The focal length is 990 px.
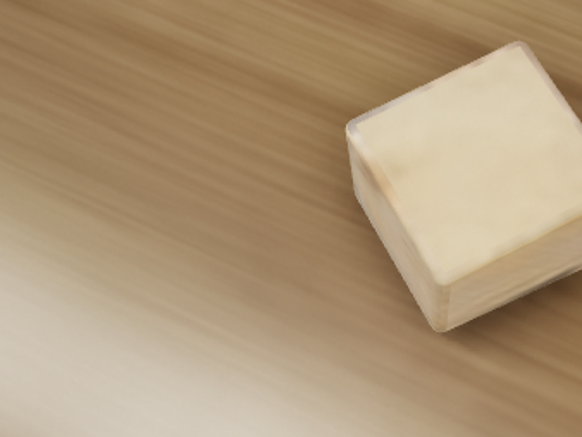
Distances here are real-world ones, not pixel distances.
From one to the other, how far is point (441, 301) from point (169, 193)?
0.057 m

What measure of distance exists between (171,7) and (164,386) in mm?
72

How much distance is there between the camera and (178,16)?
189 millimetres

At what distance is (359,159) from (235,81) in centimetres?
4.4

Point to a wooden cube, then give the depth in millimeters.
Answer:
[482,181], 139 millimeters

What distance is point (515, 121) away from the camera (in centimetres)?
14.2

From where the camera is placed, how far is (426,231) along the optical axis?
0.452ft

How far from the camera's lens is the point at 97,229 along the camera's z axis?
175 millimetres

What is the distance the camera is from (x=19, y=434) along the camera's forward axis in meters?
0.164

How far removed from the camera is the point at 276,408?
16.1 cm

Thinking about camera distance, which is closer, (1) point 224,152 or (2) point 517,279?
(2) point 517,279

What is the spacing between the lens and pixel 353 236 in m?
0.169

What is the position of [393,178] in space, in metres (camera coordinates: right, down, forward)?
(0.015, -0.006, 0.141)

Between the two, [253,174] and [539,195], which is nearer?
[539,195]

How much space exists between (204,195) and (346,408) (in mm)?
45

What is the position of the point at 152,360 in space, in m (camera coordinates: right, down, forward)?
(-0.023, 0.023, 0.166)

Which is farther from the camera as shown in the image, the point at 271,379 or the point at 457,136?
the point at 271,379

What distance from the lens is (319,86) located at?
18.0 cm
